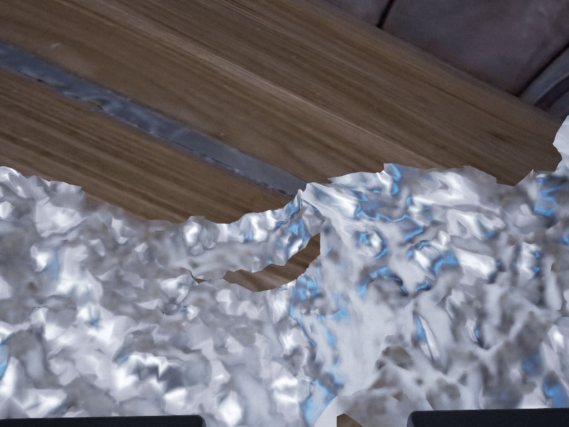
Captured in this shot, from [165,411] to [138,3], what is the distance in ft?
1.16

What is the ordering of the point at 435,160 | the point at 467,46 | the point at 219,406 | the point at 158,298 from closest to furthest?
the point at 219,406 → the point at 158,298 → the point at 435,160 → the point at 467,46

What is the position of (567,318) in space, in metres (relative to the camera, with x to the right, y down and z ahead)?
(0.065, 0.024, 0.141)

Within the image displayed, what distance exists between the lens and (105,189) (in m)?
0.33

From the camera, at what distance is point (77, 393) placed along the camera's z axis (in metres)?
0.18

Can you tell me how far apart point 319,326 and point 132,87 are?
0.24 meters

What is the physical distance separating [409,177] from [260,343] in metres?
0.08

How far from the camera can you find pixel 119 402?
18.9cm

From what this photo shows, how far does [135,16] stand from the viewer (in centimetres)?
44.7

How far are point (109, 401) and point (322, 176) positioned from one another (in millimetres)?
246

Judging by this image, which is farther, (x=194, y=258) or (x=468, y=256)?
(x=194, y=258)

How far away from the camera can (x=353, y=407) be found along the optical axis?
0.12 metres

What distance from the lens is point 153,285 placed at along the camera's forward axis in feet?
0.73

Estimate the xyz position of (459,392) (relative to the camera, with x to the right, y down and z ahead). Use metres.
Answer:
(0.037, 0.038, 0.131)

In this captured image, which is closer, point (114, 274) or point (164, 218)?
point (114, 274)

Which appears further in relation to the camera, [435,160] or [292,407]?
[435,160]

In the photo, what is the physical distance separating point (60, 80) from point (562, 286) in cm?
32.0

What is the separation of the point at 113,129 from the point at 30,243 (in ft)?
0.51

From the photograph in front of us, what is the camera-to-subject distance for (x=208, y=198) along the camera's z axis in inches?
13.98

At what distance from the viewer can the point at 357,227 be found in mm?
206

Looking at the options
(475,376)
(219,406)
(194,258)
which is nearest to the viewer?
(475,376)

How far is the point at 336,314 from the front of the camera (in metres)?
0.21

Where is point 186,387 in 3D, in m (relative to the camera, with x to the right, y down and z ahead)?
(-0.032, 0.057, 0.199)
